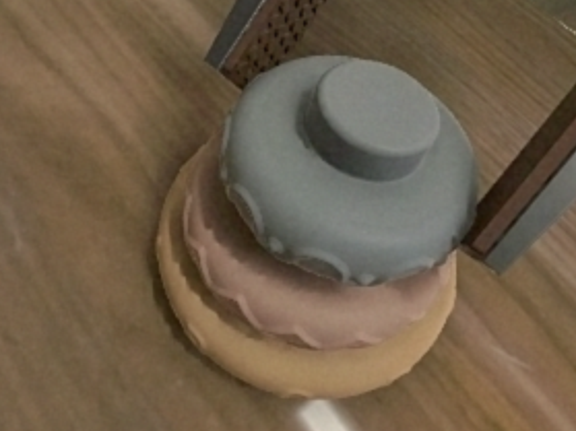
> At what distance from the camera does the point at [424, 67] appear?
The depth is 19.1 centimeters.
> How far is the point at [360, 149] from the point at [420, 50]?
16.0 centimeters or so.
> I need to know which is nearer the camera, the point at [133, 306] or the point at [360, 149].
That's the point at [360, 149].
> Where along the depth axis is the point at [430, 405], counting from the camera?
I'd say 11.2 centimeters.
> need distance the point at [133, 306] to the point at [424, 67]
Around 17.2 centimeters, point to point.
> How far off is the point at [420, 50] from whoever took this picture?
I'd estimate 19.7 centimeters.
